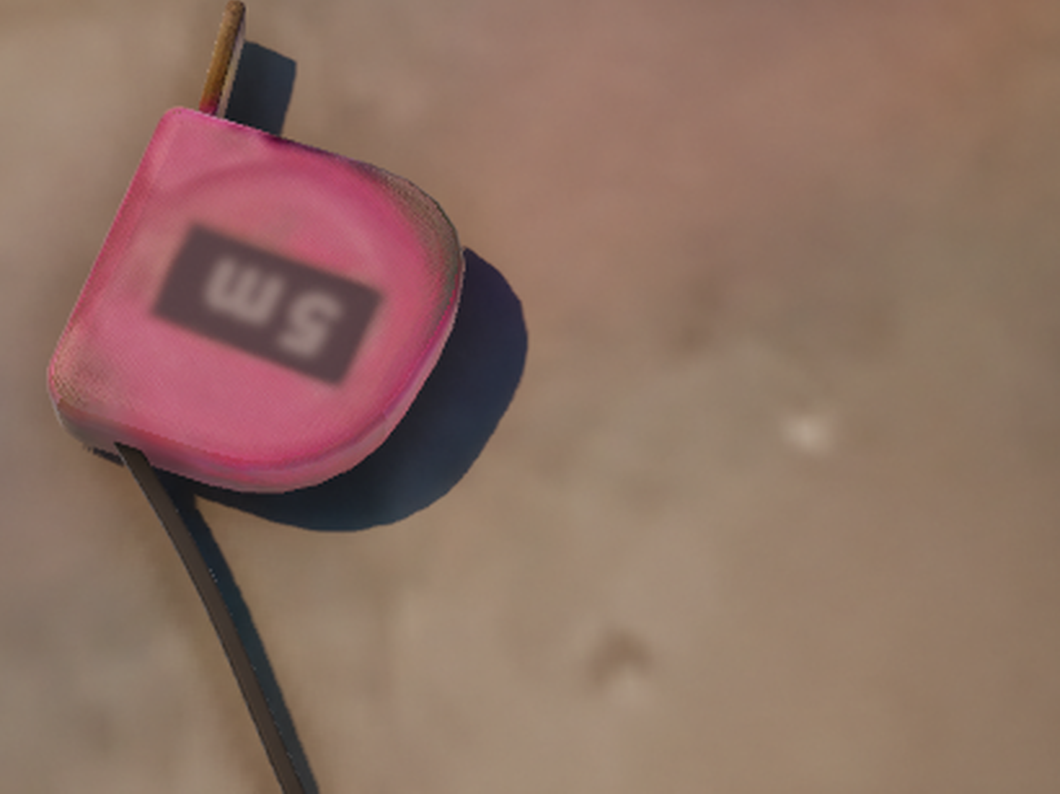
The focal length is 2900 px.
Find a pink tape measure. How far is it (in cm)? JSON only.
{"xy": [308, 311], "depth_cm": 54.5}
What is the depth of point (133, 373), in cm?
54.2
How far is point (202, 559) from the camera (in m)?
0.55
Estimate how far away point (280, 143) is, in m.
0.56
